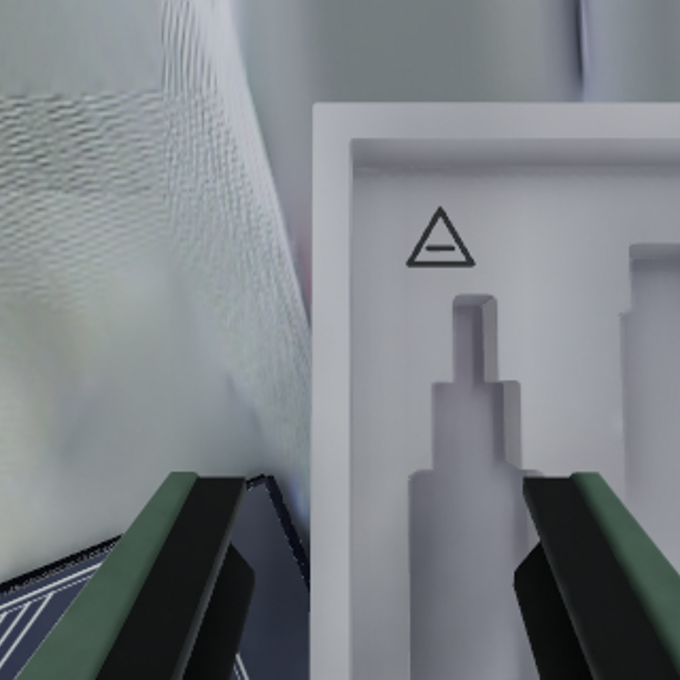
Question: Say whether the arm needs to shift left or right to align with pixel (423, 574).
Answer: Going by the photo, right.

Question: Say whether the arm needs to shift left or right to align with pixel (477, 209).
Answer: Going by the photo, right.

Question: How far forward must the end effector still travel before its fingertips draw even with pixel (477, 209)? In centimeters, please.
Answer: Around 7.4 cm to go.

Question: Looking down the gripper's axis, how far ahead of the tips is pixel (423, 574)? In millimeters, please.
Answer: Still 51 mm.

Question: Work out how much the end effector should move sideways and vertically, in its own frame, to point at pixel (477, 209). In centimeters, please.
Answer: Move 2.4 cm to the right and 4.1 cm up.

